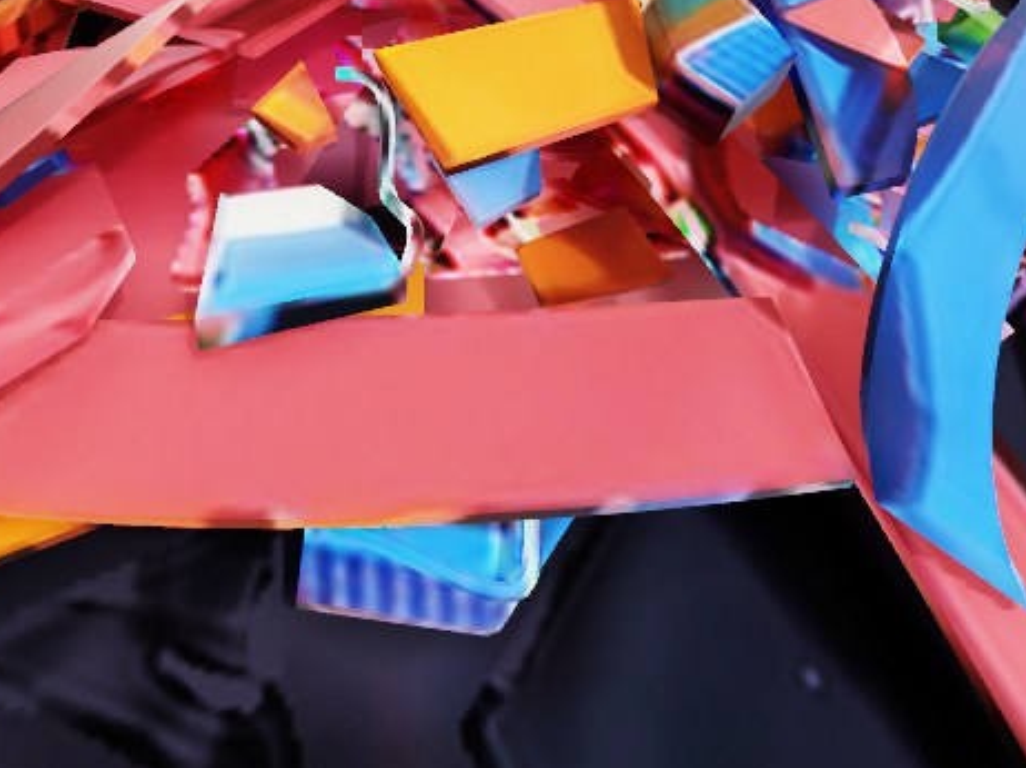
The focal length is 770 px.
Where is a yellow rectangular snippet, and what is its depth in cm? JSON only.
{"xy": [538, 74], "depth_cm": 12.9}
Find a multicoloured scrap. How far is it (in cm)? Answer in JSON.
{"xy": [713, 58], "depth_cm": 12.4}
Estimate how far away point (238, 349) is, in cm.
9.2
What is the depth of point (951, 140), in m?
0.11
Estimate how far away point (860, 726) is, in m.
0.09
